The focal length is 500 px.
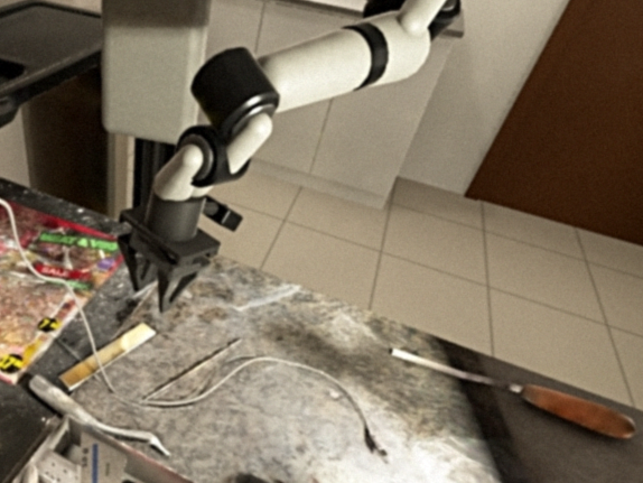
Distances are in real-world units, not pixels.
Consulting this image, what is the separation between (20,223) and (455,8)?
64.5 cm

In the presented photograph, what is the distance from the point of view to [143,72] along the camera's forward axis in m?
0.785

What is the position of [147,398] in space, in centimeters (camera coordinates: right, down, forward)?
(-19.7, 17.7, 52.5)

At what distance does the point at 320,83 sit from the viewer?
481 mm

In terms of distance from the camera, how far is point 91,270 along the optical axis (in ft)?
2.129

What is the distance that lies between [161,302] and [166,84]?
1.446 feet

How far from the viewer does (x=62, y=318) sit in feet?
1.871

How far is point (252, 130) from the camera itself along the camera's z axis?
0.429 metres

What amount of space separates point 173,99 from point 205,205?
36.0 cm

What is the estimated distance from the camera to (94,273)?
646mm

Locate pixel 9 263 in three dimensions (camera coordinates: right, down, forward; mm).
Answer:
(-438, 31, 612)

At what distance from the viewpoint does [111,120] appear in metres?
0.829

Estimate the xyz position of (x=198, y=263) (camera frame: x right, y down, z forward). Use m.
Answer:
(-0.135, 0.024, 0.518)

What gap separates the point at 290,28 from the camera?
2265 millimetres

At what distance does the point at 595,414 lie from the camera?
0.683m
